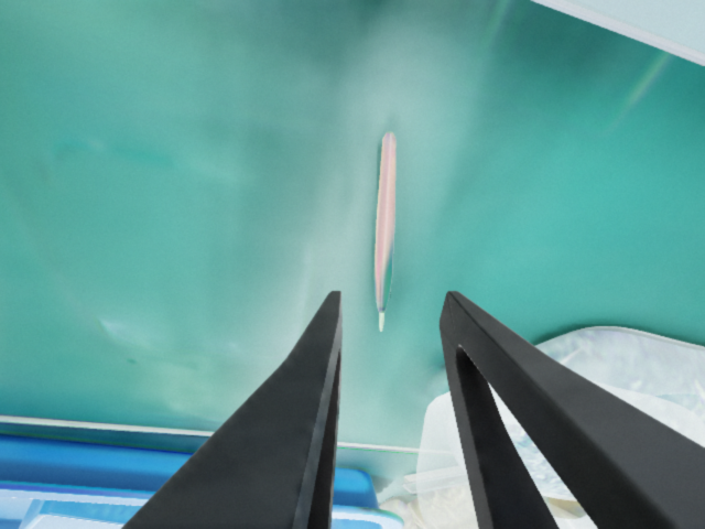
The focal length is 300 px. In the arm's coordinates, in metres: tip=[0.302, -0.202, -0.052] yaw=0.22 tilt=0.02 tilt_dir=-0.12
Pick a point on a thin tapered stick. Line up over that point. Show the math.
Thin tapered stick: pixel (383, 197)
Where the gripper would land: (384, 264)
Gap right in the image ≈ -0.002 m
Gap up in the image ≈ 0.024 m
Image right, in the arm's axes = (cos(yaw), sin(yaw)) = (cos(0.22), sin(0.22)) = (0.976, 0.218)
Image up, in the arm's axes = (-sin(yaw), cos(yaw)) = (-0.218, 0.976)
Move = gap right · image right + gap up · image up = -0.002 · (0.976, 0.218) + 0.024 · (-0.218, 0.976) = (-0.007, 0.023) m
Target = tip + move = (0.302, -0.202) + (-0.007, 0.023) = (0.295, -0.179) m
Length of the move = √((-0.007)² + 0.023²) = 0.024 m
Already lined up (within 0.02 m)? 0.024 ≥ 0.02, so no
